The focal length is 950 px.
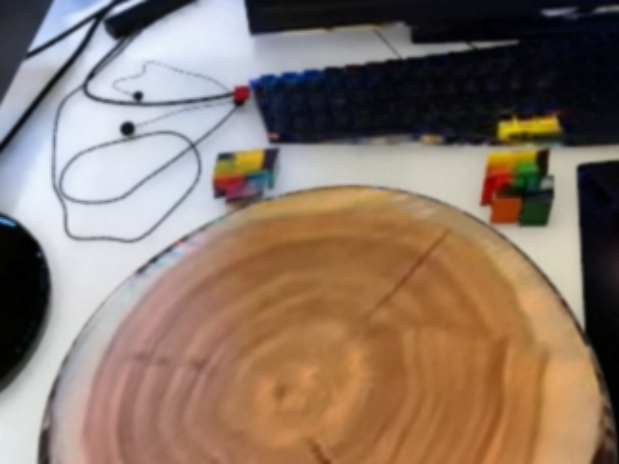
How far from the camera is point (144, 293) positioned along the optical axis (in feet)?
2.19

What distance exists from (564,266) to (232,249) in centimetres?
27.1

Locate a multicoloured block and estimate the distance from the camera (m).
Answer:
[516,168], 0.779 m

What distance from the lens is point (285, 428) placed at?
23.35 inches

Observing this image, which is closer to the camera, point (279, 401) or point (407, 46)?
point (279, 401)

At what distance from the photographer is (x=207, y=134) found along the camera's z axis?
33.65 inches

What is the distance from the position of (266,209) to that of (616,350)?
11.10 inches

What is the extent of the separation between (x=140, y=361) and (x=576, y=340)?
0.946 feet

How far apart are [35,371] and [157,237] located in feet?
0.49

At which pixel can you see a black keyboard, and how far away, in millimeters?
(442, 88), 872 millimeters

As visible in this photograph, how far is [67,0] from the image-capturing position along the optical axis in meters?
1.00

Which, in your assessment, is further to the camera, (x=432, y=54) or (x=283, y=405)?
(x=432, y=54)

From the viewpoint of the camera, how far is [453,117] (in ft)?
2.80

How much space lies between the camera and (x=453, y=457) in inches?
22.60

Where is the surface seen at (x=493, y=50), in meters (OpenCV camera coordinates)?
(0.178, -0.175, 0.907)

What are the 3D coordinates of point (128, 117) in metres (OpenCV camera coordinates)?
(-0.169, -0.107, 0.884)

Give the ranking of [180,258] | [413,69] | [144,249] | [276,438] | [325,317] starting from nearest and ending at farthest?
[276,438]
[325,317]
[180,258]
[144,249]
[413,69]

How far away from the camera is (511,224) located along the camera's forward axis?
0.79 metres

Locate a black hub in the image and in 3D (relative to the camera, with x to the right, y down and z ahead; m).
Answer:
(117, 31), at (-0.194, -0.202, 0.950)

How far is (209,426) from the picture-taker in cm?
59.5
